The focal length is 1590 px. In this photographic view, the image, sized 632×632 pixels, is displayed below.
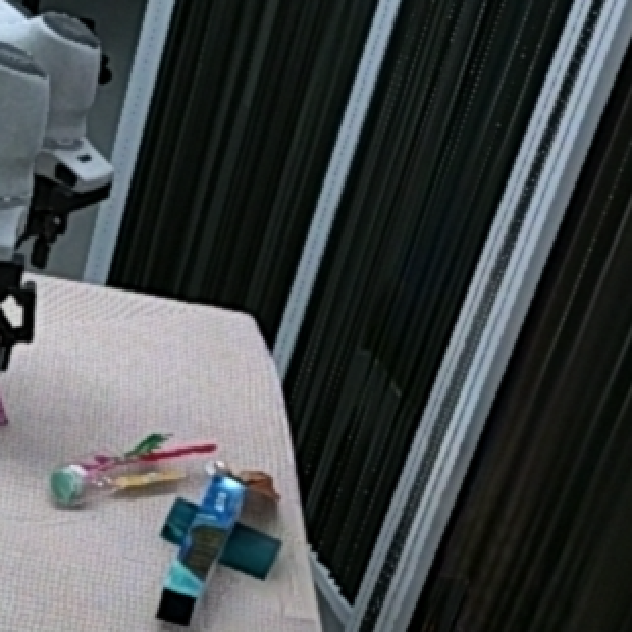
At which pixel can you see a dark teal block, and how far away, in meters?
[239, 553], 1.954 meters

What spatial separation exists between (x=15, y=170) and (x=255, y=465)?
783mm

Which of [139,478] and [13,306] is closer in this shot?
[139,478]

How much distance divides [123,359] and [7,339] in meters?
0.730

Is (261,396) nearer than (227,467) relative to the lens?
No

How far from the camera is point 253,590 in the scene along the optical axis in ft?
6.342

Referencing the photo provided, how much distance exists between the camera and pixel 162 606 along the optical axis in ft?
5.973

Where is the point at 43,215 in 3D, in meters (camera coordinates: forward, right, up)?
(1.978, -0.335, 0.124)

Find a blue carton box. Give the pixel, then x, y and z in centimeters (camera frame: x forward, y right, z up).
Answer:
[182,596], at (180.8, -15.1, -31.8)

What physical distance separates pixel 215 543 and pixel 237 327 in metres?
0.702

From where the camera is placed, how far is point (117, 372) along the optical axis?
7.559 feet

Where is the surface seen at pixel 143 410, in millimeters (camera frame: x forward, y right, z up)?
(2230, -240, -133)

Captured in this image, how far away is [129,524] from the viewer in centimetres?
198.3

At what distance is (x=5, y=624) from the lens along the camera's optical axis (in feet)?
5.767

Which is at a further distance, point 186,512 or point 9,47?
point 186,512

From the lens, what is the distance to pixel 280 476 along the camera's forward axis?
7.141ft

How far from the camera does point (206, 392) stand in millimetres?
2322

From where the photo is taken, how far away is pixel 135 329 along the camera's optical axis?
2432mm

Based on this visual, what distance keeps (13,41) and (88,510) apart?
1.895ft
